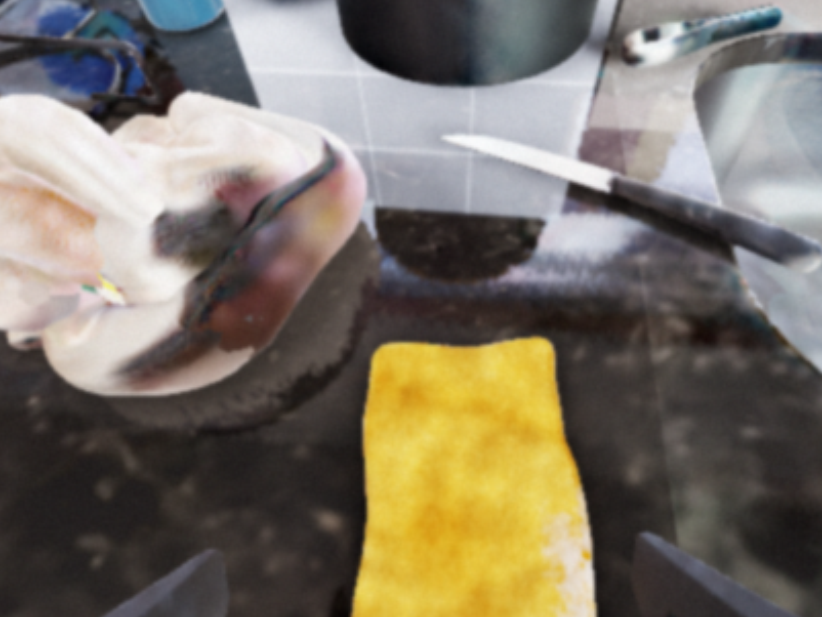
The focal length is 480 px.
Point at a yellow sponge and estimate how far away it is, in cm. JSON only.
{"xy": [470, 480], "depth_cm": 16.1}
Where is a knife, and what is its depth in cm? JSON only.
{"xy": [800, 257], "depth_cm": 21.5}
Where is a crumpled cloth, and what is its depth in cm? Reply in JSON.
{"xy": [201, 191], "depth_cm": 16.7}
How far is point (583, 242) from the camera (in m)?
0.237
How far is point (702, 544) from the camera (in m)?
0.163
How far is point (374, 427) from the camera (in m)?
0.171
